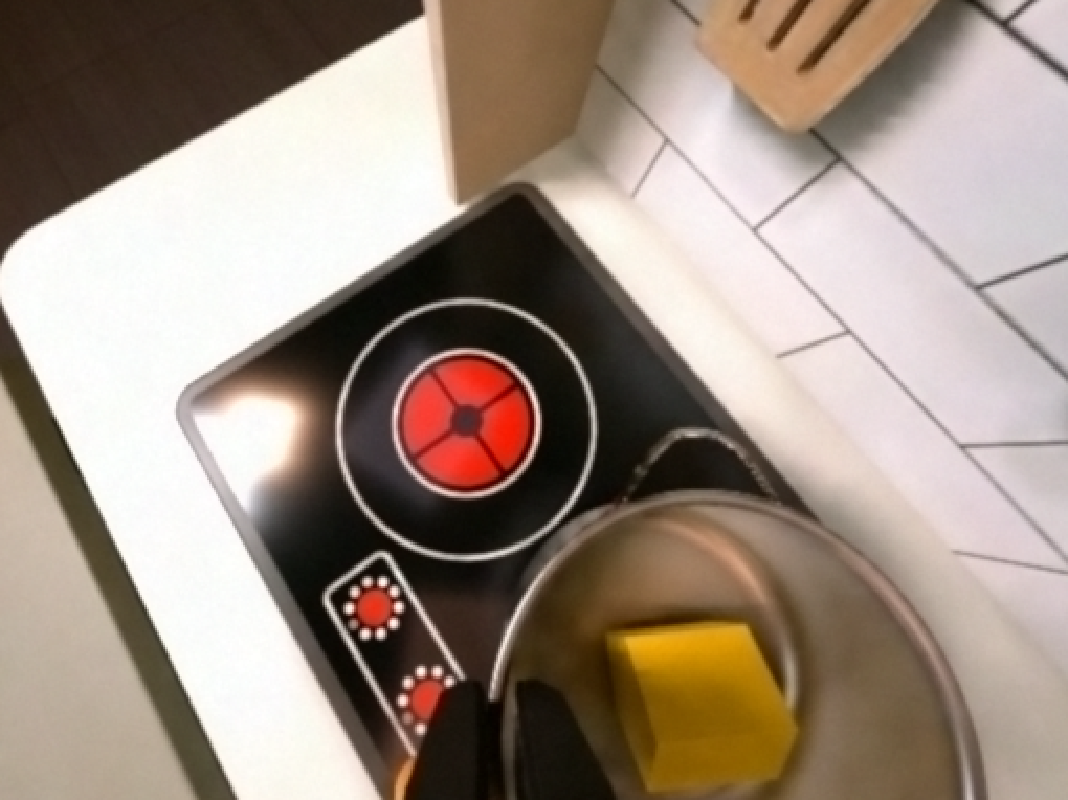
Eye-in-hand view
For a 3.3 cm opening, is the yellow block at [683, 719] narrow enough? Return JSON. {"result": false}
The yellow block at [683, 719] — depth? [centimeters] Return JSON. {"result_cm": 11.2}
